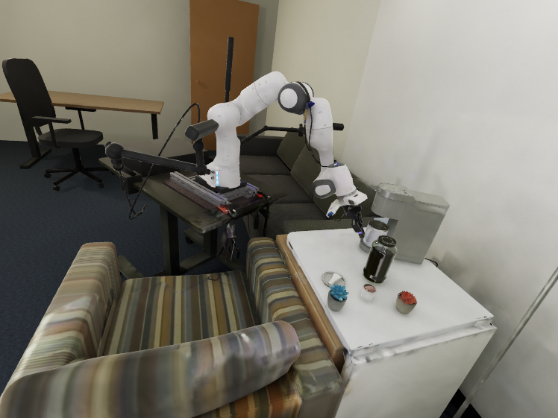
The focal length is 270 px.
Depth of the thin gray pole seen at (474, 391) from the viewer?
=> ~0.911 metres
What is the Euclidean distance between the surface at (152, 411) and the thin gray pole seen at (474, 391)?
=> ~0.993 metres
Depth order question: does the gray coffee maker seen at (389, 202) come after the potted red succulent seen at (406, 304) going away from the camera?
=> yes
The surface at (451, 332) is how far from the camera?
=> ~0.922 metres
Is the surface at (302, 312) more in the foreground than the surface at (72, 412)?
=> no
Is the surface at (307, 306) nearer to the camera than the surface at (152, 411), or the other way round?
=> the surface at (152, 411)
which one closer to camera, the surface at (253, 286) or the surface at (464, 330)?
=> the surface at (464, 330)
